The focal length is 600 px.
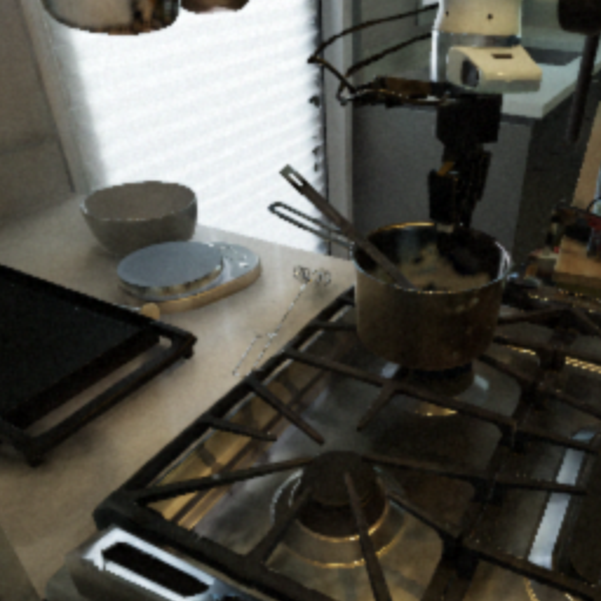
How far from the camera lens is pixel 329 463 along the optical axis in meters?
0.56

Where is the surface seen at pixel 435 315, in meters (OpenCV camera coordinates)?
(0.139, 0.021, 0.575)

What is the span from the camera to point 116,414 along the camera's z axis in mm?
668

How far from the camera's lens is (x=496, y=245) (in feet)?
2.13

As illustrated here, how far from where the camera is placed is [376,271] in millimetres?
712

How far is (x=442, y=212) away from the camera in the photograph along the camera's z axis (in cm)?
64.7

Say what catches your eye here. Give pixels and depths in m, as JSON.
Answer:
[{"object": "black tray", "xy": [43, 348], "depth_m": 0.756}, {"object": "metal pot", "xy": [456, 280], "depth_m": 0.717}]

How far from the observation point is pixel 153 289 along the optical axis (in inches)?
32.59

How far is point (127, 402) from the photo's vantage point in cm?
68.5

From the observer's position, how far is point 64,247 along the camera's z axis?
3.450 feet

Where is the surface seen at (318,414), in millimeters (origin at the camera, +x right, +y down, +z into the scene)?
(29, 140, 689)
